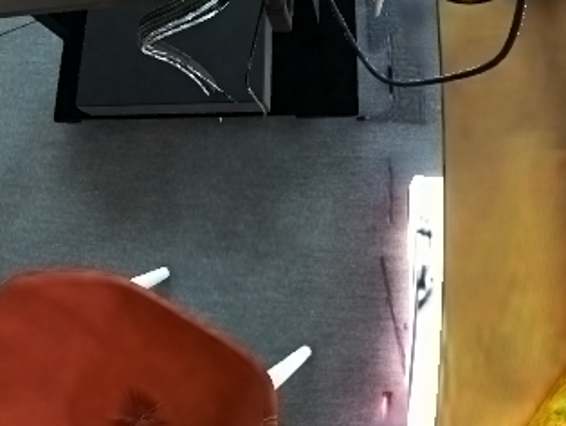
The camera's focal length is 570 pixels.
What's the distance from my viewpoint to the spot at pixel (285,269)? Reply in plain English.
From the viewpoint of this photo, the spot at pixel (285,269) is 1.41 metres away.
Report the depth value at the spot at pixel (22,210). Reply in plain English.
The camera sees the spot at pixel (22,210) at a depth of 1.54 metres.
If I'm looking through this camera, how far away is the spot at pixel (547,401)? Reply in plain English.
The estimated depth of the spot at pixel (547,401) from the camera is 0.63 metres.
